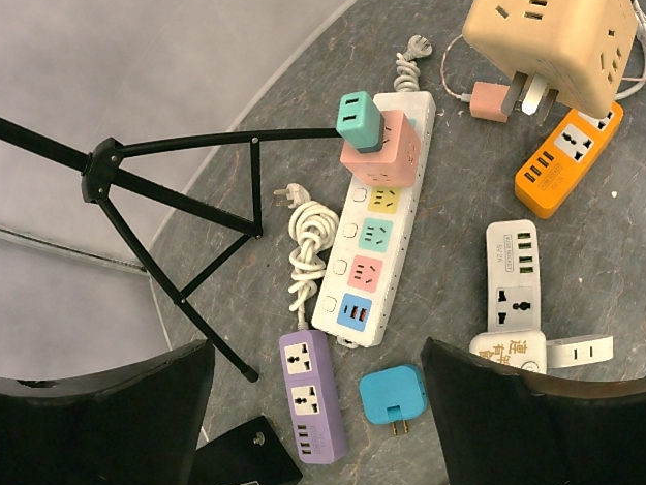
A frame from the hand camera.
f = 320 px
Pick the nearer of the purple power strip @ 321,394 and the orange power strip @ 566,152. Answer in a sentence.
The purple power strip @ 321,394 and the orange power strip @ 566,152 differ in depth, and the closer of them is the orange power strip.

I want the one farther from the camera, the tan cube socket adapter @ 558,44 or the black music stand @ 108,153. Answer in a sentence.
Of the tan cube socket adapter @ 558,44 and the black music stand @ 108,153, the one with the larger depth is the black music stand.

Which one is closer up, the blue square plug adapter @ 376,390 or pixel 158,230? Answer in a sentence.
In the comparison between the blue square plug adapter @ 376,390 and pixel 158,230, the closer to the camera is the blue square plug adapter @ 376,390.

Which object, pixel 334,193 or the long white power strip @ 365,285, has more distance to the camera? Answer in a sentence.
Given pixel 334,193 and the long white power strip @ 365,285, the farther one from the lens is pixel 334,193.

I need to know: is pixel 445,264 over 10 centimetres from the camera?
Yes

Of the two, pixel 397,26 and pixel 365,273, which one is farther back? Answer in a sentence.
From the camera's viewpoint, the farther of pixel 397,26 and pixel 365,273 is pixel 397,26.

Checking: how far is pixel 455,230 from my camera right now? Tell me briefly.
The depth of pixel 455,230 is 31.3 centimetres.

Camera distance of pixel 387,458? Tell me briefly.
Pixel 387,458 lies at roughly 28.5 centimetres from the camera.

